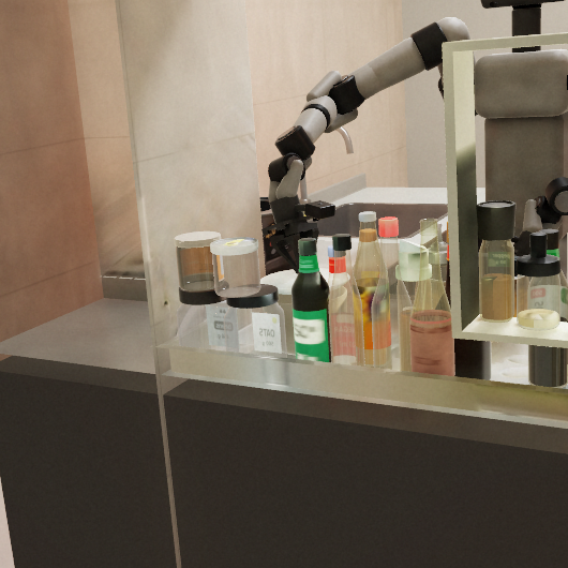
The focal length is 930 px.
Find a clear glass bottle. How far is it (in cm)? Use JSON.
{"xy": [435, 335], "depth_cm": 145.0}
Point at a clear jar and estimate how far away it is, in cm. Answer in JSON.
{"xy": [236, 257], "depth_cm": 159.2}
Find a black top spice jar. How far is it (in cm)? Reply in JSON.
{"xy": [547, 309], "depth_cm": 135.3}
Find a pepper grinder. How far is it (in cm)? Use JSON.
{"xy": [494, 292], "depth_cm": 140.4}
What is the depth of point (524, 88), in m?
1.951
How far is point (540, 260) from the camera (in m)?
1.345
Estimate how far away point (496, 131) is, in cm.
203.4
